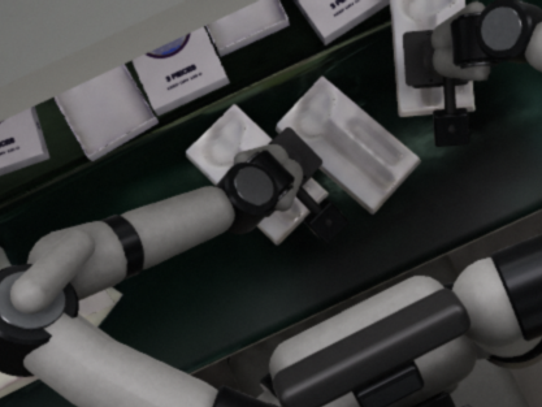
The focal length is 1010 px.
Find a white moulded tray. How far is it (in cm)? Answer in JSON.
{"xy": [382, 168], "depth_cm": 136.5}
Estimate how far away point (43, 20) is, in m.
0.49
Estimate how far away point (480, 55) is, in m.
1.10
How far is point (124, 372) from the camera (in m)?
0.89
